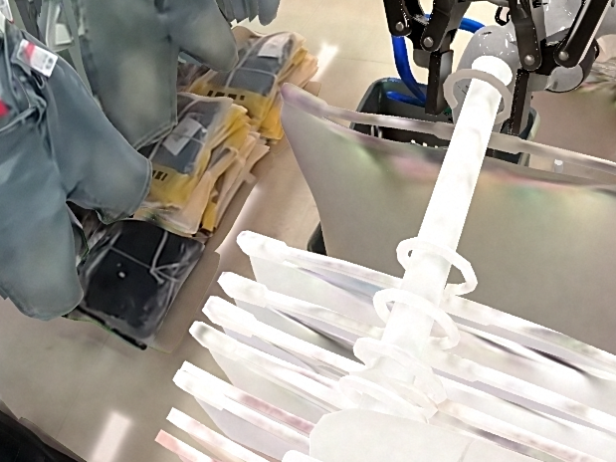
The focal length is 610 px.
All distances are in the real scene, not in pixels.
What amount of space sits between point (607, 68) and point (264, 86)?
1.21 meters

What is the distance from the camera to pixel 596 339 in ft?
1.69

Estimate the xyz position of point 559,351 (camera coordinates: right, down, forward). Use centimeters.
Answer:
(14.7, 7.2, 33.1)

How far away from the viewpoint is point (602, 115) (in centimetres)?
136.2

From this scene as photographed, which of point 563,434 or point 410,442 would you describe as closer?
point 410,442

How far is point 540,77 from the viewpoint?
30.2 cm

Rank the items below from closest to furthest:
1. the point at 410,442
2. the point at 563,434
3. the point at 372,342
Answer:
the point at 410,442, the point at 372,342, the point at 563,434

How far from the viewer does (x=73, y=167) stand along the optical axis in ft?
4.08

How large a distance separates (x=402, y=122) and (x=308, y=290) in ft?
0.41

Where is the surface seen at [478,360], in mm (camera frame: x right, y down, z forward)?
(101, 78, 346)

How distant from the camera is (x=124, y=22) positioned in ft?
4.50

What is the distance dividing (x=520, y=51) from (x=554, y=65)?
2.0 centimetres

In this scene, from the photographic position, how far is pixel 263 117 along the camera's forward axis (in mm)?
2055

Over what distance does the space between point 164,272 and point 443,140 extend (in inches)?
37.69

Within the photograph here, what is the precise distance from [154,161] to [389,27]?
1.68 metres

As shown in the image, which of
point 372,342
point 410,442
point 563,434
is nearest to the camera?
point 410,442

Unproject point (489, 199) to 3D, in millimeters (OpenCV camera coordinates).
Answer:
(125, -22, 408)

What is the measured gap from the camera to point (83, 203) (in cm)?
145.5

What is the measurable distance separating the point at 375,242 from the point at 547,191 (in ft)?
0.60

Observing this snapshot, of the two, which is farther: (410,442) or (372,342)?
(372,342)

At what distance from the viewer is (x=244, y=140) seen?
2.00 m

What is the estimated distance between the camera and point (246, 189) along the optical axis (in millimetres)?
2078
